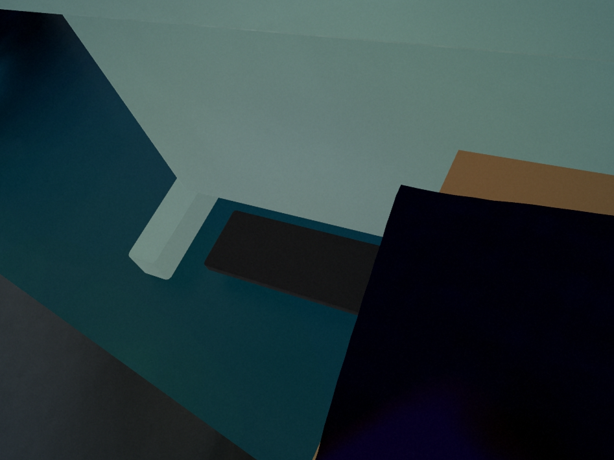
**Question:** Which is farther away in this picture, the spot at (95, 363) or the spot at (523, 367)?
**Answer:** the spot at (523, 367)

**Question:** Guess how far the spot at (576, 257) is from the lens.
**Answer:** approximately 24.5 cm

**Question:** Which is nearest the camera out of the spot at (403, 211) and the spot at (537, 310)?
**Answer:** the spot at (537, 310)

